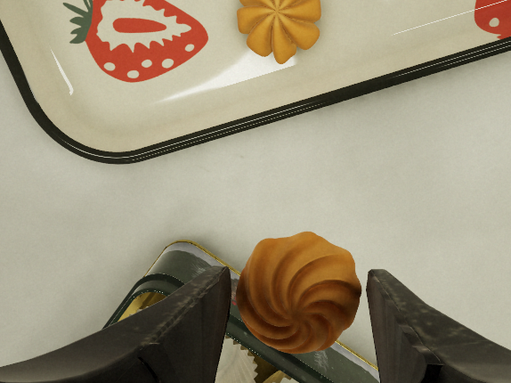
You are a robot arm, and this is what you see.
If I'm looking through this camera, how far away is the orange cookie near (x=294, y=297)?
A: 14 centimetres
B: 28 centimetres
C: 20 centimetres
A
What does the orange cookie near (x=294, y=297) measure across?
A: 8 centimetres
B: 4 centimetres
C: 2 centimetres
B
